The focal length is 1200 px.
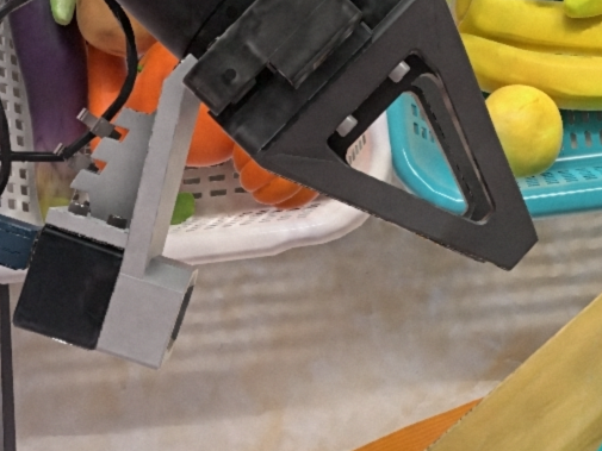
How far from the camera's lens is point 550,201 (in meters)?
0.625

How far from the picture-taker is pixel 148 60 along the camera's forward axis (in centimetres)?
71.3

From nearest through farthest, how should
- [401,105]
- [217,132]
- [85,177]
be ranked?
[85,177] → [401,105] → [217,132]

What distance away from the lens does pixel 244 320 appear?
2.467 ft

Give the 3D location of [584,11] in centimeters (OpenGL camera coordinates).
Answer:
(16.6, 12.6, -69.8)

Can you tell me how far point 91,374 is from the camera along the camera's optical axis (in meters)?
0.763

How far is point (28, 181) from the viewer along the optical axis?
0.766m

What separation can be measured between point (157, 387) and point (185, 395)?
18 mm

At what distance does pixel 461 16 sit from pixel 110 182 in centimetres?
31.9

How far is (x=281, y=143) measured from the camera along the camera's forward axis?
0.321 meters

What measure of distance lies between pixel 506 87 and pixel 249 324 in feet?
0.703

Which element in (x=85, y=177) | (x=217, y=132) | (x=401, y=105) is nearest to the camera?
(x=85, y=177)

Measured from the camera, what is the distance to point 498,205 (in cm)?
33.7

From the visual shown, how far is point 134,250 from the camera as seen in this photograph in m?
0.347

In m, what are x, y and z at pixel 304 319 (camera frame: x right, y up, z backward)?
(0.002, -0.058, -0.746)

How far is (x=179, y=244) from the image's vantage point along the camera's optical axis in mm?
654

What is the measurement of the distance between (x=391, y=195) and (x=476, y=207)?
0.063m

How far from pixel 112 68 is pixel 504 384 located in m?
0.436

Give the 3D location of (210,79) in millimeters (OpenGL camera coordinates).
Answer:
(-23, 38, -313)

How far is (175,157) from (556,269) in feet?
1.371

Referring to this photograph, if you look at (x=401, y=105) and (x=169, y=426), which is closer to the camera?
(x=401, y=105)

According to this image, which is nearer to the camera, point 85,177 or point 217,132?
point 85,177

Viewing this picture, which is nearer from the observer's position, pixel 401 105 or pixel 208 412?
pixel 401 105
